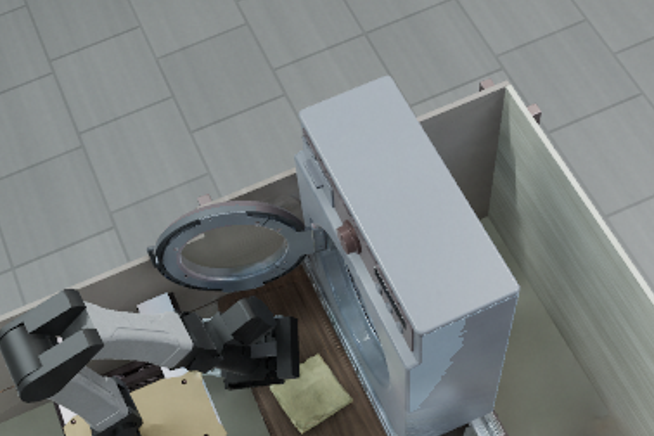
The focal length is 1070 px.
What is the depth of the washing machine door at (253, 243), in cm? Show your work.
Actual size: about 25.3 cm
Opposite edges: (150, 258), (311, 235)
Apparent size = sqrt((311 - 150)^2 + (258 - 235)^2) = 163 px
Depth = focal length * actual size / apparent size = 1070 * 25.3 / 163 = 166.1 cm
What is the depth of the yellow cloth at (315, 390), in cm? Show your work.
Actual size: about 10.5 cm
Opposite edges: (285, 412), (335, 376)
Apparent size = sqrt((335 - 285)^2 + (412 - 376)^2) = 62 px
Depth = focal length * actual size / apparent size = 1070 * 10.5 / 62 = 181.2 cm
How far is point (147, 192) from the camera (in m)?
3.060
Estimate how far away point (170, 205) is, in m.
3.033
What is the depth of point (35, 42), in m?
3.377
